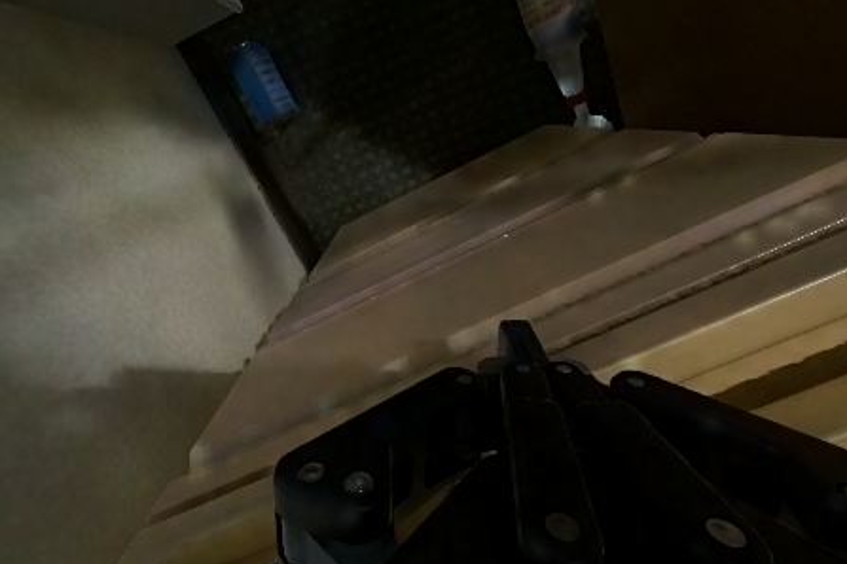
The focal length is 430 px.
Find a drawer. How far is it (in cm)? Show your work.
Location: (455, 228)
Opposite edges: (278, 318), (677, 130)
Size in the image = sqrt((677 - 278)**2 + (318 - 130)**2) = 441 px
Physical size ~ 38.6 cm
Depth = focal length * physical size / size in the image = 430 * 38.6 / 441 = 37.6 cm
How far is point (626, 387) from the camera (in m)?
0.111
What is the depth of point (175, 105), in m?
0.563
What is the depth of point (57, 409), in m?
0.275
